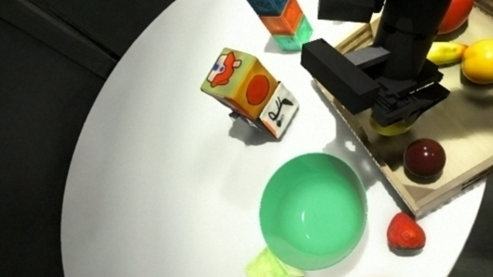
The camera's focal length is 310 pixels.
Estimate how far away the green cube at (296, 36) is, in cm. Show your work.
Actual size ≈ 7.6 cm
Edges: (280, 47), (311, 26)
Size in the image = √((311 − 280)² + (47 − 26)²) = 37 px
Distance from the camera = focal length × actual size ÷ size in the image = 310 × 7.6 ÷ 37 = 63.7 cm
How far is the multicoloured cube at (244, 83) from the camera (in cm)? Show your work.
Actual size ≈ 10.5 cm
Edges: (213, 65), (270, 98)
Size in the image = √((270 − 213)² + (98 − 65)²) = 66 px
Distance from the camera = focal length × actual size ÷ size in the image = 310 × 10.5 ÷ 66 = 49.3 cm
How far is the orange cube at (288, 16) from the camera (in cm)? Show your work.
Actual size ≈ 7.4 cm
Edges: (268, 30), (300, 8)
Size in the image = √((300 − 268)² + (30 − 8)²) = 39 px
Distance from the camera = focal length × actual size ÷ size in the image = 310 × 7.4 ÷ 39 = 58.8 cm
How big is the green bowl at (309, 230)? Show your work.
Actual size ≈ 15.5 cm
Edges: (313, 152), (313, 270)
Size in the image = 270 − 152 = 118 px
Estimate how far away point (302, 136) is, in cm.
55.2
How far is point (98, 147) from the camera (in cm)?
83.7
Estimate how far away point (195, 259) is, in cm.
55.5
